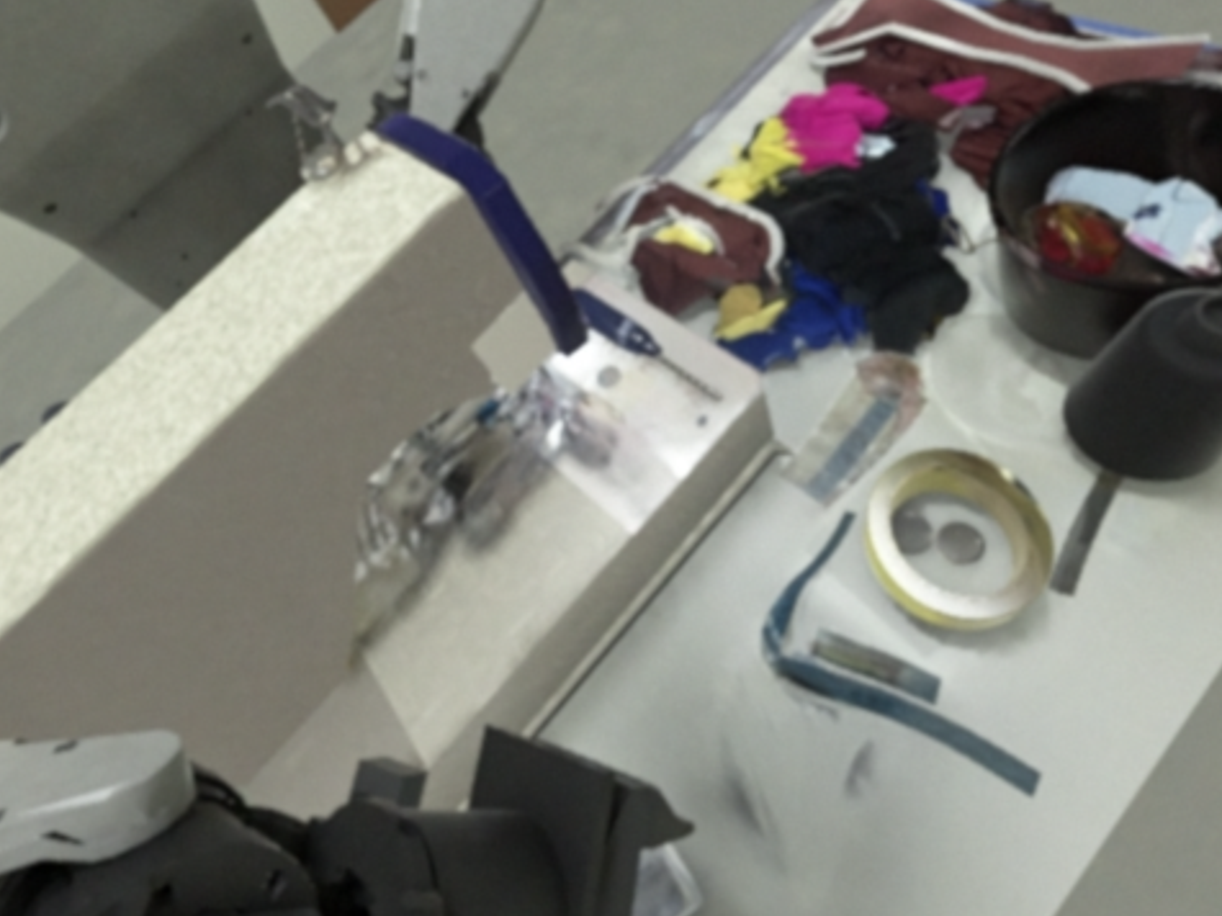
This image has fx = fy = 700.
Operator: Along whichever side is longest, how long is the whitish strip near [847, 423]?
a. 126 millimetres
b. 58 millimetres
Robot: a
